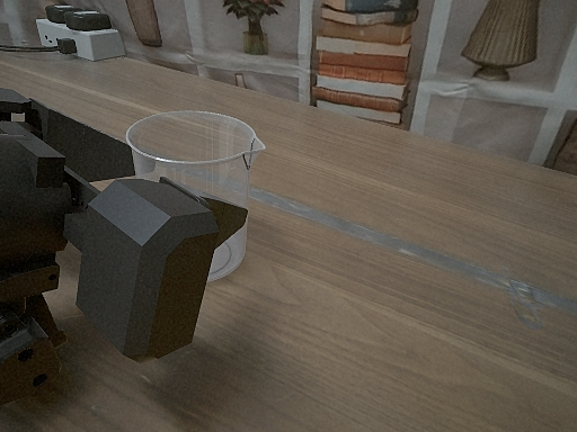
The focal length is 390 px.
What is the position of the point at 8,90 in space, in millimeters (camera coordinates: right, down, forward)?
(-161, -72, 221)

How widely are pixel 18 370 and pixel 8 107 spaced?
13.2 centimetres

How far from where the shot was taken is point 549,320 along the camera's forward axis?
265 millimetres

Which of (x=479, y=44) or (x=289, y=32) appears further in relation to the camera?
(x=289, y=32)

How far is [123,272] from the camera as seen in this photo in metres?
0.13

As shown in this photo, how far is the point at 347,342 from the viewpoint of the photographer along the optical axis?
23.3cm

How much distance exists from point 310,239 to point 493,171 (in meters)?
0.27

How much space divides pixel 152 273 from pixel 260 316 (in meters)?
0.13

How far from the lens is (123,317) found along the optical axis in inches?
5.20

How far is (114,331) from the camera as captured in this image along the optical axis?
137 mm

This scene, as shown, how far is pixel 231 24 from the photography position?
57.6 centimetres

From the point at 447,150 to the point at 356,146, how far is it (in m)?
0.12

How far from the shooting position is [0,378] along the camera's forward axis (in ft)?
0.50

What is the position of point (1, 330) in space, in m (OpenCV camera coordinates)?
(-0.115, 0.046, 0.155)

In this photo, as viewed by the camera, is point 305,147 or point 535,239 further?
point 305,147

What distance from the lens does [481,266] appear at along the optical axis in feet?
1.01

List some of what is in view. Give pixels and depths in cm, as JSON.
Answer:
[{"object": "white power strip", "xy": [99, 44], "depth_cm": 65.4}]

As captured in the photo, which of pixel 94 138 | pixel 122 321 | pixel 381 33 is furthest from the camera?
pixel 381 33
